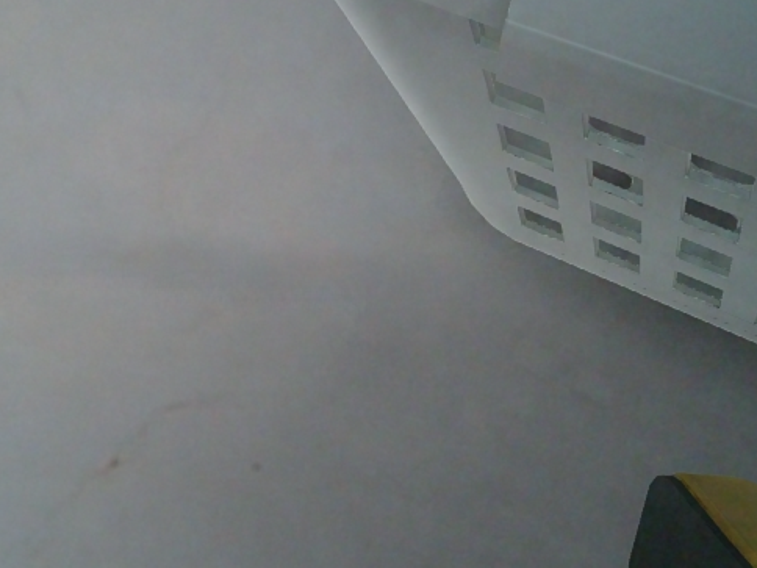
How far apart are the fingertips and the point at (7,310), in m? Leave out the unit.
0.105

